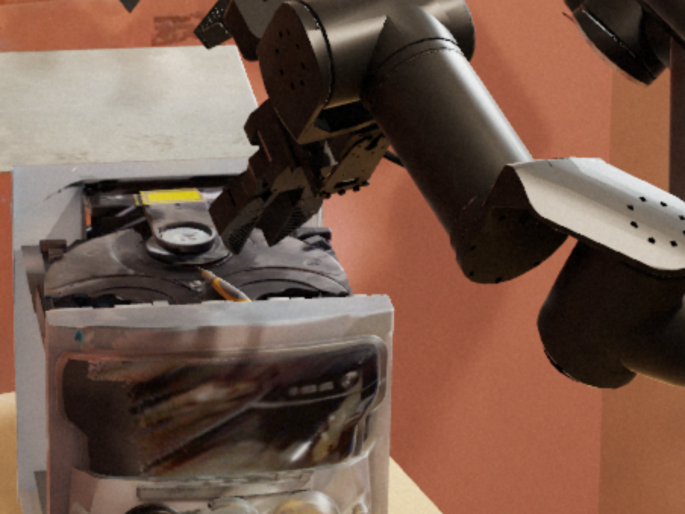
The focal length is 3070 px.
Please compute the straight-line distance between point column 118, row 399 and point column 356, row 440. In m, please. 0.20 m
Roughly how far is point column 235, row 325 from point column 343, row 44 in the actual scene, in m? 0.38 m
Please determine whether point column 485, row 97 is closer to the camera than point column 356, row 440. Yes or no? yes
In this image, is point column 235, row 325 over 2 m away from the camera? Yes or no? yes
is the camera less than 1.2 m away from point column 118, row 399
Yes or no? no
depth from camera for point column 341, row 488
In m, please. 2.43 m
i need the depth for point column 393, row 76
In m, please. 2.06 m
